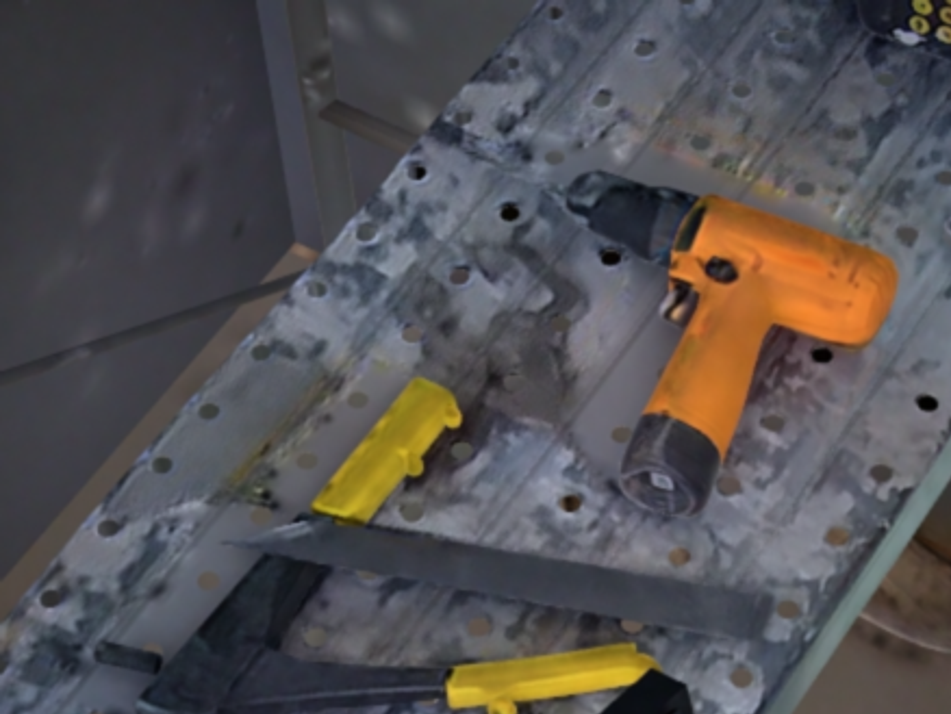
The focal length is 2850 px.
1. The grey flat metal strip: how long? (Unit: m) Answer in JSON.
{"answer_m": 0.26}
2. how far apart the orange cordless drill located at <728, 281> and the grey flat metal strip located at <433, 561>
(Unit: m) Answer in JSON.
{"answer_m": 0.24}
